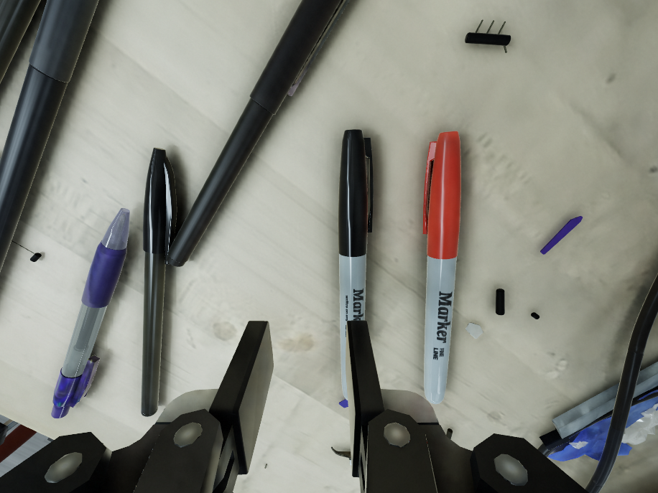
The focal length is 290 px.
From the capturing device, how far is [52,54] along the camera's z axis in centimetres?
10.4

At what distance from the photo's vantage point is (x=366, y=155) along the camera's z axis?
11.5 centimetres

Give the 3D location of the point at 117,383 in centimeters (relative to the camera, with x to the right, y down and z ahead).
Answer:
(-12.4, 8.1, 16.6)

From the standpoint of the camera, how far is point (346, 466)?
18.3cm

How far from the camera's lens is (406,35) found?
10.9 cm

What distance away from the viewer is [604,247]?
132 mm

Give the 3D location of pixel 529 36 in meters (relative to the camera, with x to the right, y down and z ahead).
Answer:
(0.073, -0.077, 0.108)

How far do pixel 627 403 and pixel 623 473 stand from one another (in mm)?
91

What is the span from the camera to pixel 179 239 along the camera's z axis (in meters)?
0.127

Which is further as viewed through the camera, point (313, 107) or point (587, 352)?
point (587, 352)

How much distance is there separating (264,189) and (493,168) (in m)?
0.098

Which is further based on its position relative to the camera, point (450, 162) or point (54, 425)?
point (54, 425)

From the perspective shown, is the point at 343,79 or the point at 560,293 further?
the point at 560,293

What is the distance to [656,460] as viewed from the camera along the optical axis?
173 mm

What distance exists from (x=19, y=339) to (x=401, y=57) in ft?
0.783

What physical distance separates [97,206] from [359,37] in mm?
134

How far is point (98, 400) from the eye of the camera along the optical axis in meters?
0.171
